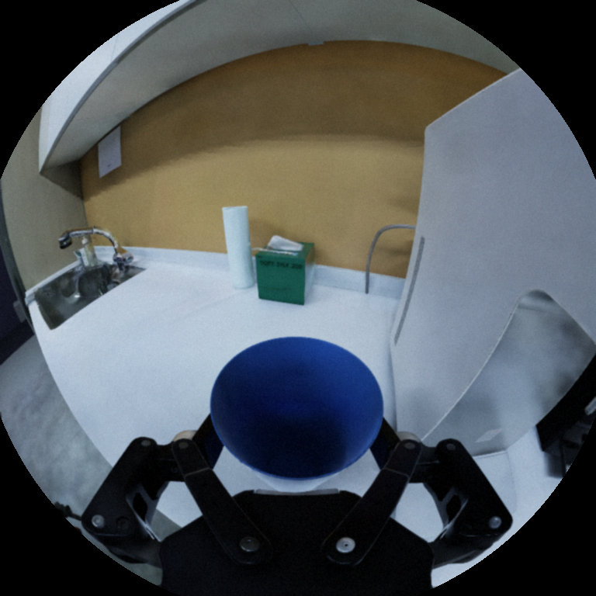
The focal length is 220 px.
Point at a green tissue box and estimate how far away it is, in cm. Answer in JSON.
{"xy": [286, 272], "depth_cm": 48.1}
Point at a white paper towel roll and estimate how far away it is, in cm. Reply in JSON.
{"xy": [241, 267], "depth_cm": 54.7}
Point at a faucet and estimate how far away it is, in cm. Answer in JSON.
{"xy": [64, 243], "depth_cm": 47.9}
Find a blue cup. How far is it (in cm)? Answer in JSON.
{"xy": [335, 407], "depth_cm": 14.9}
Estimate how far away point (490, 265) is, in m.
0.106
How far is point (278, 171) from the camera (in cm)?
51.3
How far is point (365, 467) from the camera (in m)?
0.203
